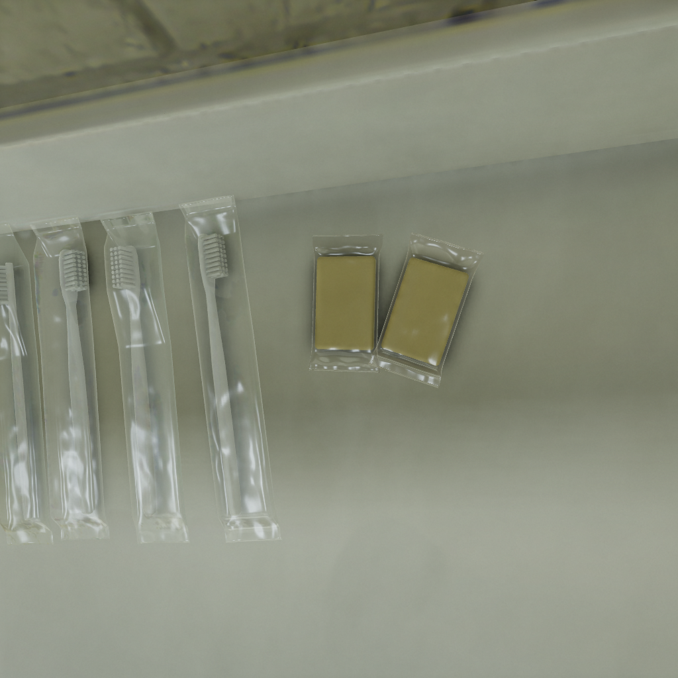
Input: Pixel 481,324 — depth (m)?
Output: 0.248
Input: If you measured from the camera, would pixel 77,615 or the beige soap packet near 359,259 be closer?
Output: beige soap packet near 359,259
Input: What's the distance to pixel 482,659 from the camera position (m)?
Output: 0.245
Input: Guess how far the plastic packet near 412,321 is from the lens. Give it in m.
Output: 0.245
